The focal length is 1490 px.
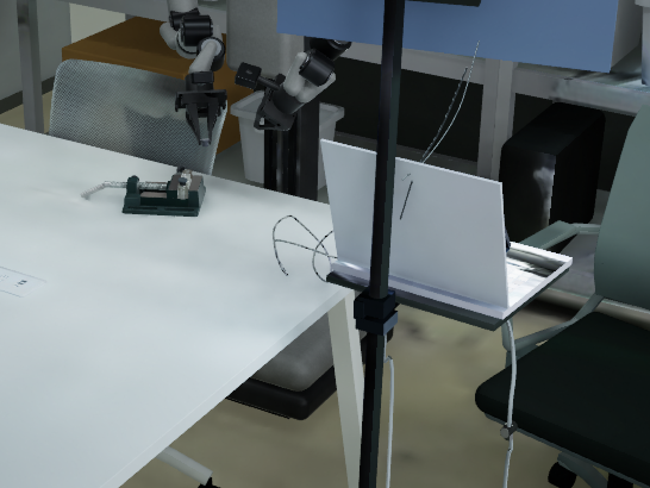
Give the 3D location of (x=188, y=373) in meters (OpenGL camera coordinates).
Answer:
(-0.219, -0.207, -2.393)

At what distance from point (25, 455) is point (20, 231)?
2.518ft

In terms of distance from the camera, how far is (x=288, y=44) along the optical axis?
3.364m

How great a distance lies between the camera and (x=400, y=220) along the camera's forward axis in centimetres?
238.3

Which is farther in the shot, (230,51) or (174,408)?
(230,51)

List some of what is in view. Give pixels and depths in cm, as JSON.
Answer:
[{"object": "flat white strip", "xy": [25, 283], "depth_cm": 265.2}, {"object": "bench vise", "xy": [155, 195], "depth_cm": 295.3}]

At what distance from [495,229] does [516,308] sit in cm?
17.8

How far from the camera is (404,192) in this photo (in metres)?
2.341

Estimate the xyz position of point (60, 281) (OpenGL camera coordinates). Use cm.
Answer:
(-47.3, -6.7, -266.9)

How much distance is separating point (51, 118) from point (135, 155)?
22.1 cm

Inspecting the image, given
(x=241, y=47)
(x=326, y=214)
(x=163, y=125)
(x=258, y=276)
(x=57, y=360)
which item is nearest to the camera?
(x=57, y=360)

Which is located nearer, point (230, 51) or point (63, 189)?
point (63, 189)

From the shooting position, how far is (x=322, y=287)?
267.3cm

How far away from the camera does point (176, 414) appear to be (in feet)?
7.484

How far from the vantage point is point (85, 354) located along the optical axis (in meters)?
2.440

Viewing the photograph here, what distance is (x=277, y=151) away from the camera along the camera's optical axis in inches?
142.43

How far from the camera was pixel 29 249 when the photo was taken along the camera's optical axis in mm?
2782

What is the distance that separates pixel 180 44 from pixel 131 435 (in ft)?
3.888
